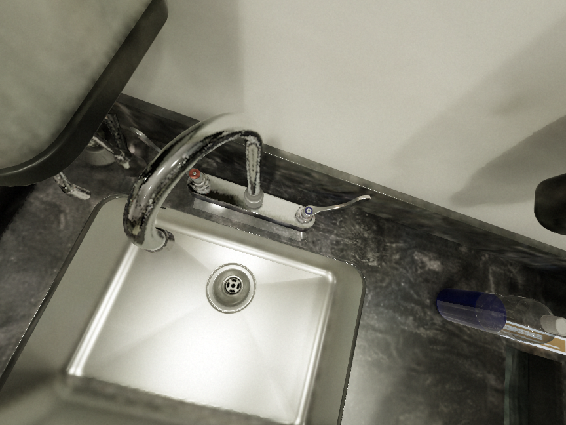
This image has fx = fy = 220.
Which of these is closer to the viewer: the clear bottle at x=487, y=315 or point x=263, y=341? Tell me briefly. Looks like the clear bottle at x=487, y=315.
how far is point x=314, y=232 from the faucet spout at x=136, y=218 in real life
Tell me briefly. approx 341 millimeters
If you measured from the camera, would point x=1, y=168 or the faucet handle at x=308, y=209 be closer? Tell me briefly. point x=1, y=168
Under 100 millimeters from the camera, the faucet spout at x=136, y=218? No
